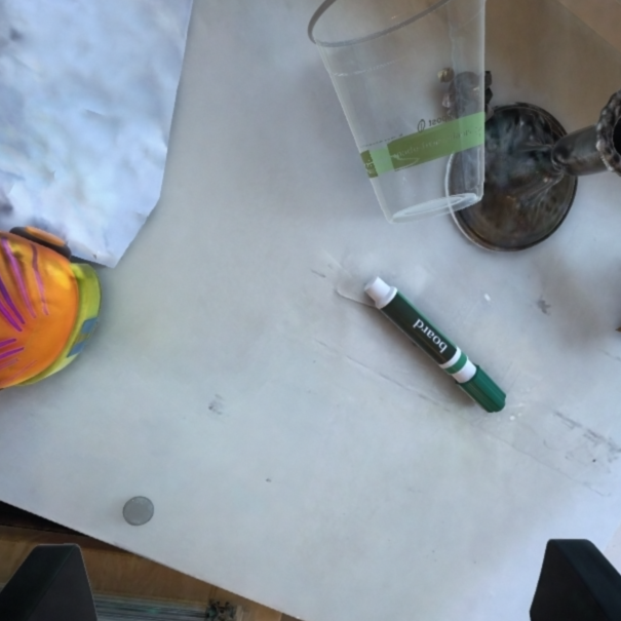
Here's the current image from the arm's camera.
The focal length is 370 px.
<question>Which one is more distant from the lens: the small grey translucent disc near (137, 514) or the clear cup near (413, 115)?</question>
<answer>small grey translucent disc</answer>
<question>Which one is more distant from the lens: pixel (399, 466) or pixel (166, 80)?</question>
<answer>pixel (399, 466)</answer>
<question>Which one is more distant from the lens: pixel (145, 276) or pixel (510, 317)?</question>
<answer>pixel (510, 317)</answer>
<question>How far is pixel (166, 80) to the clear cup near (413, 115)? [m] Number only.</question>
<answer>0.143</answer>
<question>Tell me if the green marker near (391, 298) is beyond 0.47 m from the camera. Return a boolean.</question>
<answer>false</answer>
